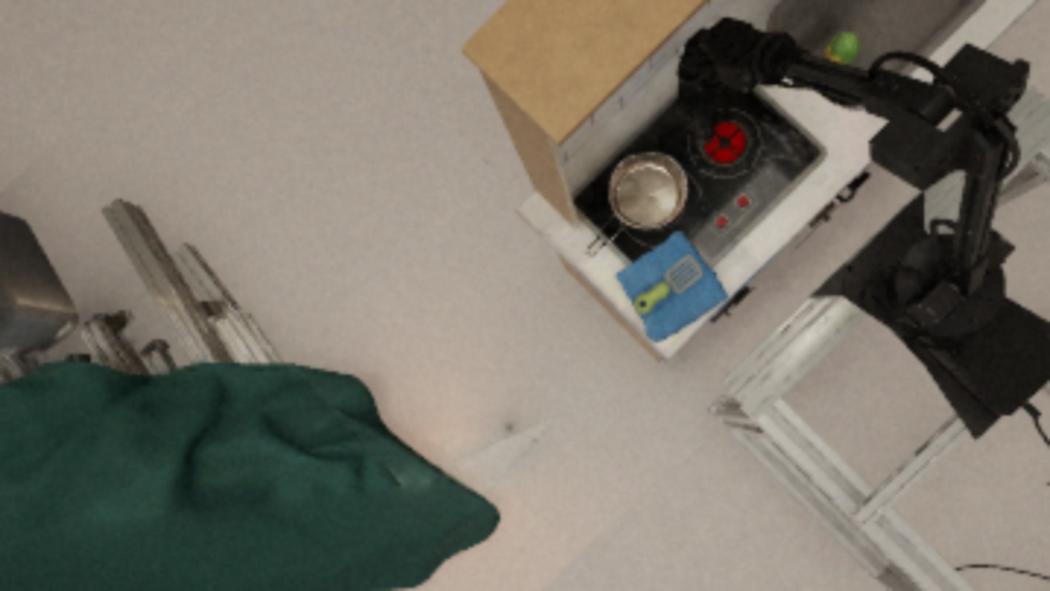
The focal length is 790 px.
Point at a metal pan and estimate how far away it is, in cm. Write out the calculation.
Location: (656, 200)
Opposite edges: (608, 196), (687, 196)
Size in the image = 687 - 608 = 79 px
Physical size ≈ 9.9 cm
Distance from the camera = focal length * physical size / size in the image = 790 * 9.9 / 79 = 99.0 cm
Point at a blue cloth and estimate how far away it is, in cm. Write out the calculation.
Location: (641, 270)
Opposite edges: (645, 254), (693, 321)
Size in the image = sqrt((693 - 645)^2 + (321 - 254)^2) = 82 px
Physical size ≈ 10.3 cm
Distance from the camera = focal length * physical size / size in the image = 790 * 10.3 / 82 = 99.2 cm
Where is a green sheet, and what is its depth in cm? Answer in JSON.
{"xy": [33, 492], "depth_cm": 153.6}
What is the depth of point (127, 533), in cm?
148.7
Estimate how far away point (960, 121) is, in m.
0.564
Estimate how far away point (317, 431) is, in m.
1.466
